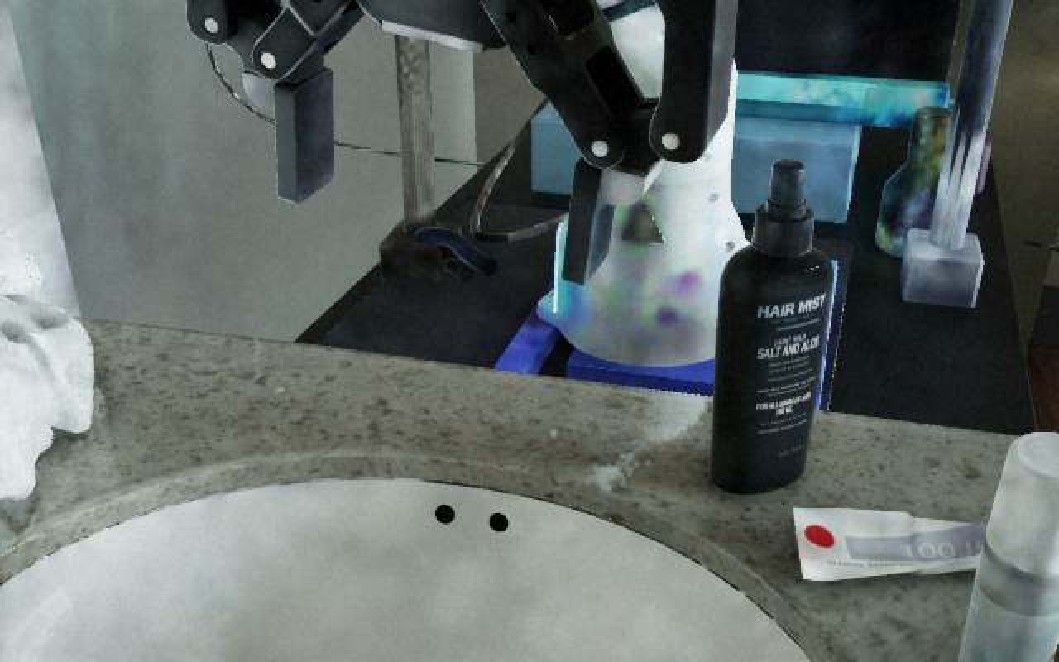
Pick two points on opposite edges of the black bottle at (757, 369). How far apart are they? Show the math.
Actual span ~ 5.4 cm
Edge pixels: (715, 367), (820, 373)
Apparent span = sqrt((820 - 715)**2 + (373 - 367)**2) = 105 px
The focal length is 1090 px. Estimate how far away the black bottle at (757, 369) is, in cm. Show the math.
Depth = focal length * actual span / apparent span = 1090 * 5.4 / 105 = 56.1 cm
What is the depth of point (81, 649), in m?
0.570
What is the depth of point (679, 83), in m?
0.261
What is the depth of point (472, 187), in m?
1.304
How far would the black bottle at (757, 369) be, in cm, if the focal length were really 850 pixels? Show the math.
Depth = focal length * actual span / apparent span = 850 * 5.4 / 105 = 43.7 cm
